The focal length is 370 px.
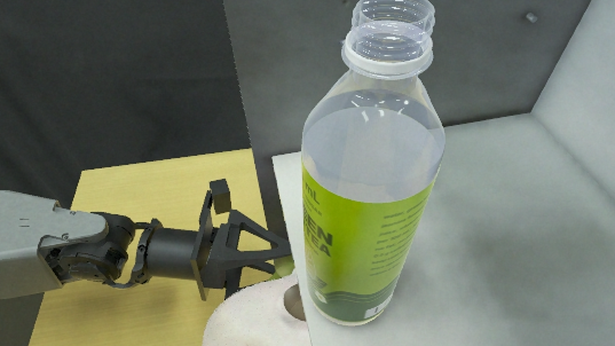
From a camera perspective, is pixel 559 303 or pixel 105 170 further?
pixel 105 170

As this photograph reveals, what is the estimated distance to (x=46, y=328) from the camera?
57.4 cm

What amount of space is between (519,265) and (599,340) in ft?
0.208

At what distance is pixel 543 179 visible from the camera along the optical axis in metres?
0.335

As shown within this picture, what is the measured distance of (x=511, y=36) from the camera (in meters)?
0.321

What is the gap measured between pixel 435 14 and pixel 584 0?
13.1 cm

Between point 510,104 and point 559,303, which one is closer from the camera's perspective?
point 559,303

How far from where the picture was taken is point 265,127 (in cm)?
33.5

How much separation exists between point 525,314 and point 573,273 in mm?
55

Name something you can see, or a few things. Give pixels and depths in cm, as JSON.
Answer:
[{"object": "clear bottle", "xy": [356, 190], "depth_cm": 14.2}]

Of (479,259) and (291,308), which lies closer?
(479,259)

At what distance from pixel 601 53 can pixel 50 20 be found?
45.61 inches

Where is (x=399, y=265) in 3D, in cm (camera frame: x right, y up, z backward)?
(4.9, -5.0, -19.8)

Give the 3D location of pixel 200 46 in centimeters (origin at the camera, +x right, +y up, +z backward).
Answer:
(-30.6, 36.1, -107.0)

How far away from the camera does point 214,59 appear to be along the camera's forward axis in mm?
1101

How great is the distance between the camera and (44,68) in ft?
3.420

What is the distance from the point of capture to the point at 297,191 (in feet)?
1.088

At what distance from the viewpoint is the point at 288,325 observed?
1.086 feet
